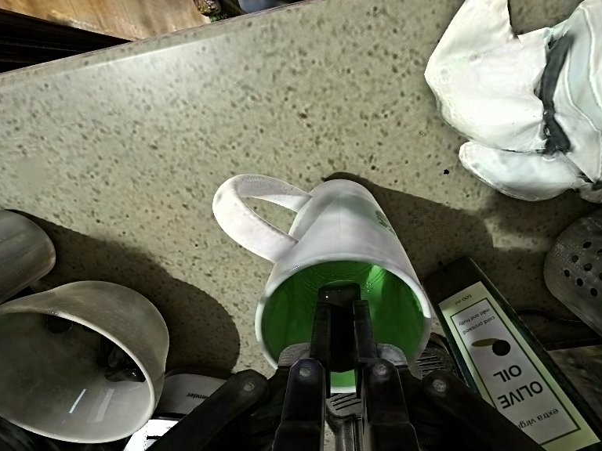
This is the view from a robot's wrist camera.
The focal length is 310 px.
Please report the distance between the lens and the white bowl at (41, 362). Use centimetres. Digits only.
33.6
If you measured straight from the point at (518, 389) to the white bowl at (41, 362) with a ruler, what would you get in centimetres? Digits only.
41.9
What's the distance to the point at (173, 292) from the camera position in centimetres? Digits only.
33.6
